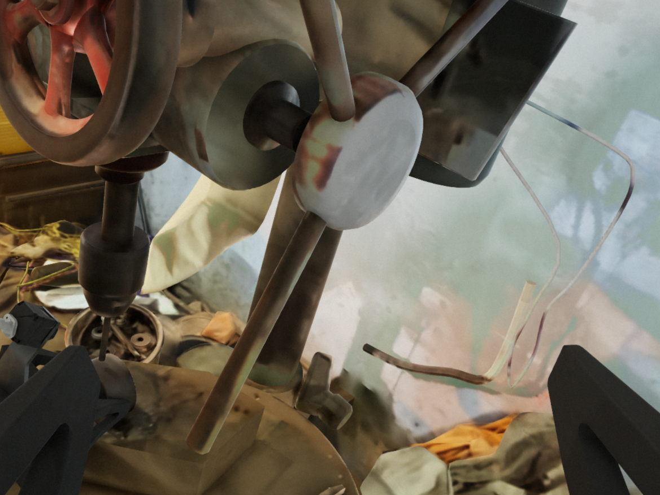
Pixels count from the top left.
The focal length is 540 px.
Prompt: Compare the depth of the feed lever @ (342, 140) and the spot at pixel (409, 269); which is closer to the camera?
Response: The feed lever @ (342, 140)

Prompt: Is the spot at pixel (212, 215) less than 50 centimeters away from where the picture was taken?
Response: No

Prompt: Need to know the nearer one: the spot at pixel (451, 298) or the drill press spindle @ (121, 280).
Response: The drill press spindle @ (121, 280)

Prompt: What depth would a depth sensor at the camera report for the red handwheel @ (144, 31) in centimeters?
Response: 18.3 centimeters

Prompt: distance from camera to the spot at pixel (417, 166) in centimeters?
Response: 63.8 centimeters

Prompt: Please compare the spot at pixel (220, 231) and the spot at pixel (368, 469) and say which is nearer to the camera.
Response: The spot at pixel (220, 231)

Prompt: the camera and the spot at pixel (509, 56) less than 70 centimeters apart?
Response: Yes

